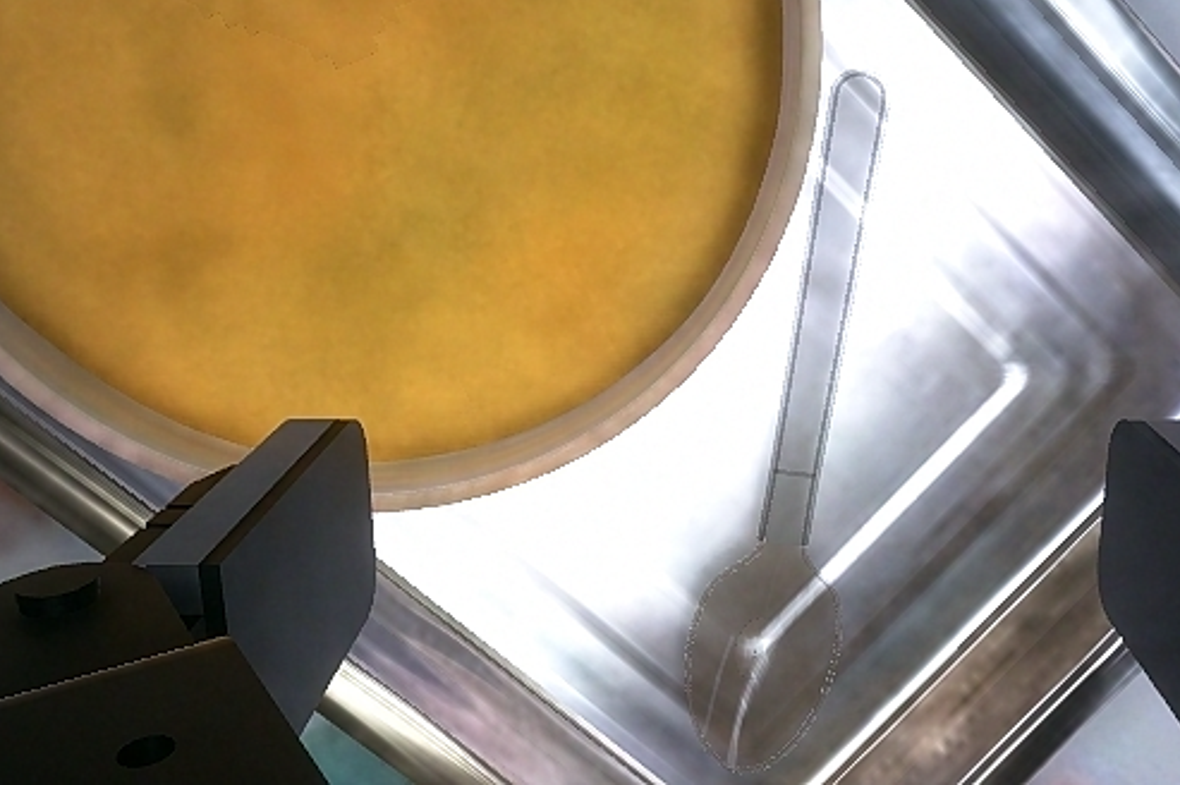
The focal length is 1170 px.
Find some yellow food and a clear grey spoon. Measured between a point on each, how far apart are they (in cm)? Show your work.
Yellow food: at (625, 51), depth ~ 15.5 cm
Clear grey spoon: at (788, 597), depth ~ 22.2 cm
Difference in the image plane ~ 9.0 cm
Depth difference = 22.2 - 15.5 = 6.7 cm
Straight-line distance = sqrt(difference in the image plane**2 + depth difference**2) = sqrt(9.0**2 + 6.7**2) = 11.2 cm
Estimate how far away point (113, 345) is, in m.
0.15
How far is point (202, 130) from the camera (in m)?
0.15
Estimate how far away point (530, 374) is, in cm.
16.3
